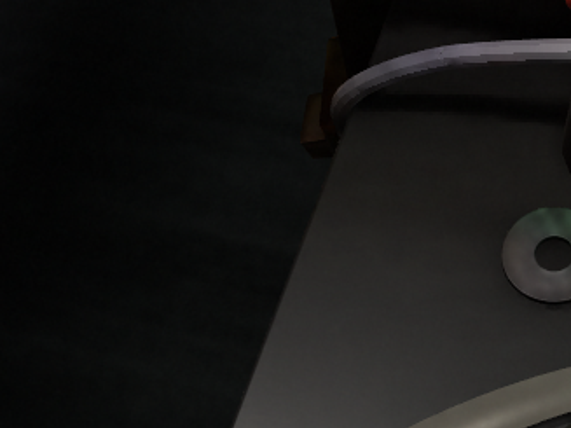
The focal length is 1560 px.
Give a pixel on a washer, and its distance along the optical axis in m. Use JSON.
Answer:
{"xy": [528, 238], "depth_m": 0.300}

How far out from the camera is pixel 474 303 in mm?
297

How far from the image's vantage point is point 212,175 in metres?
1.325

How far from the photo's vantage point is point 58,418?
1238mm

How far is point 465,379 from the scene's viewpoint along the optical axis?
0.290 m

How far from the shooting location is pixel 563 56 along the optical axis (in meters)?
0.295

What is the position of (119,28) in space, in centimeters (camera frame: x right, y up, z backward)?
(-15.0, 16.7, -141.6)

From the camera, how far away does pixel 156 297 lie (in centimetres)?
127.6

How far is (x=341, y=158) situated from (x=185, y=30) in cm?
110.1

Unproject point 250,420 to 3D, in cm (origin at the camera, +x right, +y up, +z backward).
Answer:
(-0.7, -3.9, -29.3)

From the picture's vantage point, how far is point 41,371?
1261 mm

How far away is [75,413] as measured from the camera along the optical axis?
123.8 centimetres
